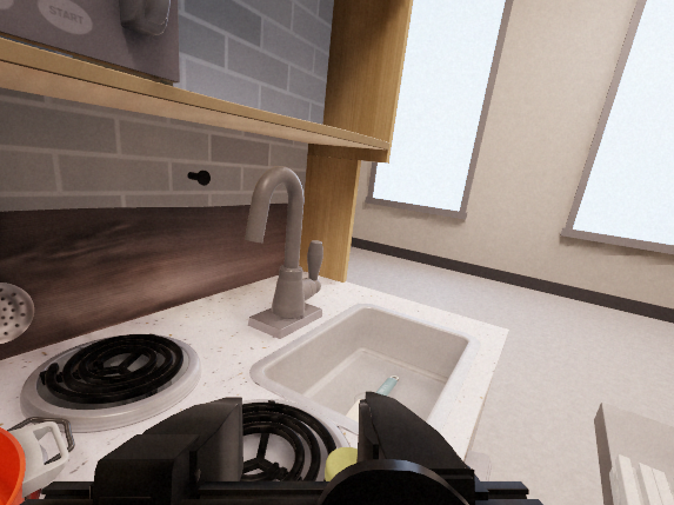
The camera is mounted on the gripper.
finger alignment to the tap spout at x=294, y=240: 38 mm left, 104 mm up
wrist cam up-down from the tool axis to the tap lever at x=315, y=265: 79 mm up
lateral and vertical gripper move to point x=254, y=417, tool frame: 50 mm left, 50 mm down
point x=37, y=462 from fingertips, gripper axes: 137 mm left, 39 mm down, 62 mm forward
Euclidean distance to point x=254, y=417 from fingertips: 167 mm
